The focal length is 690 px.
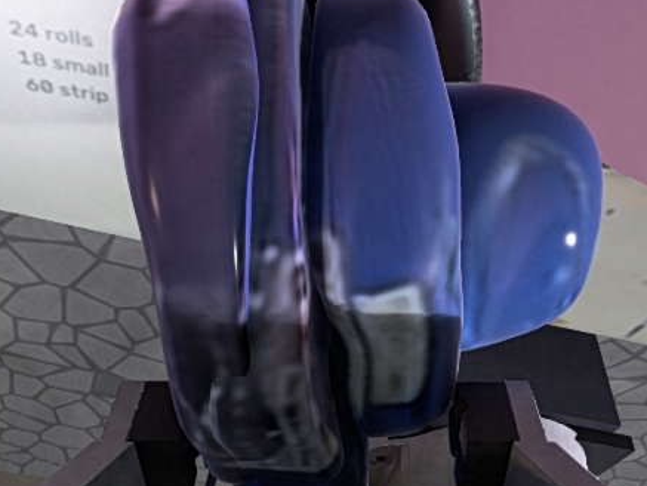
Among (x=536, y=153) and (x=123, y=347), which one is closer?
(x=536, y=153)

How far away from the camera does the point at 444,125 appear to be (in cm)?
10.9

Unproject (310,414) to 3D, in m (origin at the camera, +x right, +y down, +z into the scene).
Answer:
(-0.002, 0.027, 0.109)

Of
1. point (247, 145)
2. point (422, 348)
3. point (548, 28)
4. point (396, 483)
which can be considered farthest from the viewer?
point (396, 483)

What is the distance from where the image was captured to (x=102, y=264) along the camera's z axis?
1.736 metres

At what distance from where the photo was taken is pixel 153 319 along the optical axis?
1.898 meters

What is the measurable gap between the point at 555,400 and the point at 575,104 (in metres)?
0.269

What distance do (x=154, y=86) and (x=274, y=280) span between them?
32mm

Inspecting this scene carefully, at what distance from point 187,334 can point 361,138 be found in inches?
1.55

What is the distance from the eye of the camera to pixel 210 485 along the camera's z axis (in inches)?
18.62

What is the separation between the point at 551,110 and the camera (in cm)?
13.3

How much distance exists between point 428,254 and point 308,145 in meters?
0.025

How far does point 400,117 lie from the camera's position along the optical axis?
0.107m

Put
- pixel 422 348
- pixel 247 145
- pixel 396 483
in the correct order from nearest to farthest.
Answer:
pixel 247 145 → pixel 422 348 → pixel 396 483

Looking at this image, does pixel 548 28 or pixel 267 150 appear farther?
pixel 548 28

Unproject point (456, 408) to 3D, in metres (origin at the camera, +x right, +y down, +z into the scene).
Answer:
(0.026, 0.033, 0.134)

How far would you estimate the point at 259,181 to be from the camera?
0.100 meters

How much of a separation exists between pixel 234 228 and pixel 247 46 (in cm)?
2.6

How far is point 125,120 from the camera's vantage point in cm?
9.6

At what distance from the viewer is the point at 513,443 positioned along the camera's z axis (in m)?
0.122

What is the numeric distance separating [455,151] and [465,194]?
1.5 cm

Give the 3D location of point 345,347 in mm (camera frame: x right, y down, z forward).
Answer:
(4, 18, 118)

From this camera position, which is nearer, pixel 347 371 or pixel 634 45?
pixel 347 371
